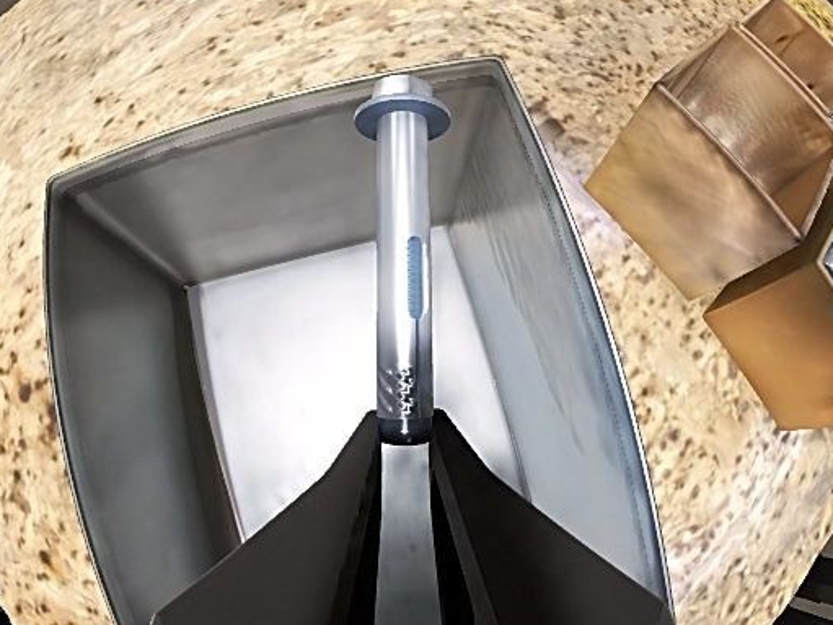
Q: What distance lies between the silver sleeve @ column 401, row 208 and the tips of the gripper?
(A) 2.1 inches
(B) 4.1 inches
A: A
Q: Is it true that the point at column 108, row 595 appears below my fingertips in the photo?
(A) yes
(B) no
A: A
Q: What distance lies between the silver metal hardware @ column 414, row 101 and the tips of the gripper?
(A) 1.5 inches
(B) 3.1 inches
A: B
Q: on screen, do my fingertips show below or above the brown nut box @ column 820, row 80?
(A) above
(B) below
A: B
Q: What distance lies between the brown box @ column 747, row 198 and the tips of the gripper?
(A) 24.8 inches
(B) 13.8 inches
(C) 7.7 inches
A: C
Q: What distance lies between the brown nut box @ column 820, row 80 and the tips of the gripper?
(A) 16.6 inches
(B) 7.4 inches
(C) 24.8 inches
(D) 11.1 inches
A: A
